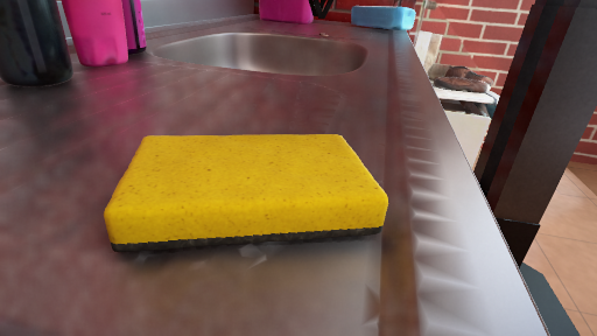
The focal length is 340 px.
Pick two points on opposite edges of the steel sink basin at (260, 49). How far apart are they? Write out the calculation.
Physical size ≈ 39.3 cm
Edges: (162, 42), (367, 62)
Size in pixels = √((367 - 162)² + (62 - 42)²) = 206 px
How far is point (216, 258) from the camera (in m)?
0.133
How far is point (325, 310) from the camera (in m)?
0.117
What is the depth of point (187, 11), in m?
0.780
